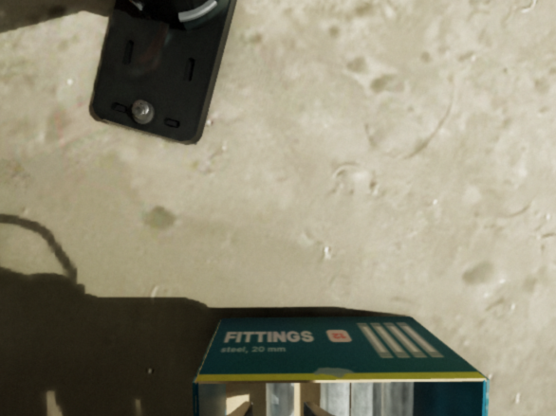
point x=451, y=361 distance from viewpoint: 0.121 metres
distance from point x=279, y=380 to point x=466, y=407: 0.098 metres
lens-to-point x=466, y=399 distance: 0.118 metres
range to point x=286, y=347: 0.131 metres
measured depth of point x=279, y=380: 0.106 metres
